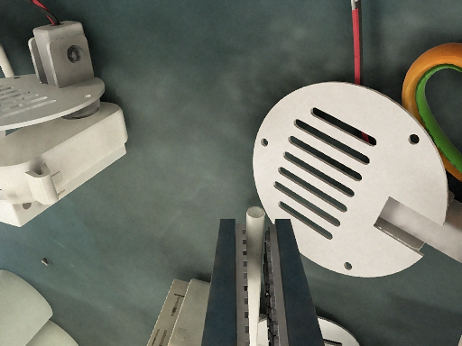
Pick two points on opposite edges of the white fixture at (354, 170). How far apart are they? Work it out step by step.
True span ≈ 8.1 cm
Edges: (339, 82), (372, 276)
Apparent span = sqrt((372 - 339)^2 + (276 - 82)^2) = 197 px
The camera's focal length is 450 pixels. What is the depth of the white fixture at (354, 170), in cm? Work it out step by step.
Distance = focal length * true span / apparent span = 450 * 8.1 / 197 = 18.5 cm
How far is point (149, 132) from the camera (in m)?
0.254
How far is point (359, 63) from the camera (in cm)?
16.5
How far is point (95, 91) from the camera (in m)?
0.211
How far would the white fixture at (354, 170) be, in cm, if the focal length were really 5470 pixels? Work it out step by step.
Distance = focal length * true span / apparent span = 5470 * 8.1 / 197 = 224.9 cm
